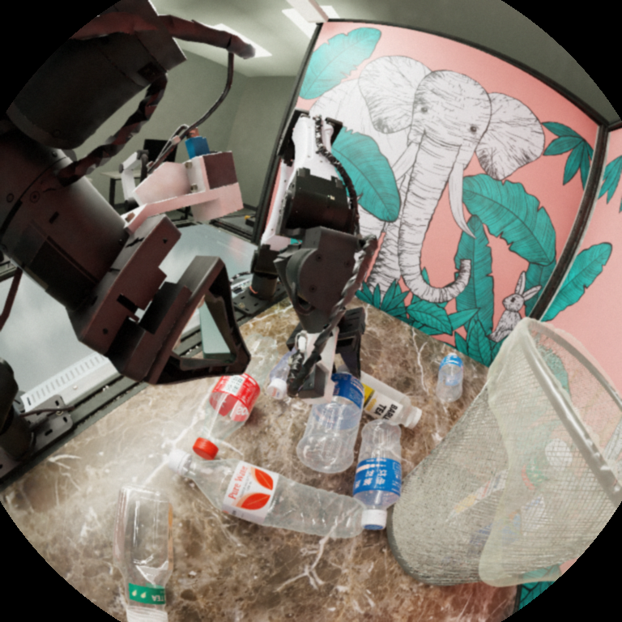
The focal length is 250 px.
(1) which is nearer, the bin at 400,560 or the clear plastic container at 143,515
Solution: The clear plastic container
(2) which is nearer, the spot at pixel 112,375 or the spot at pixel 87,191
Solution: The spot at pixel 87,191
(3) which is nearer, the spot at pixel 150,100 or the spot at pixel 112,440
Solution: The spot at pixel 150,100
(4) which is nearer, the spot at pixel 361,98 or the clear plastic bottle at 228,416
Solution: The clear plastic bottle at 228,416
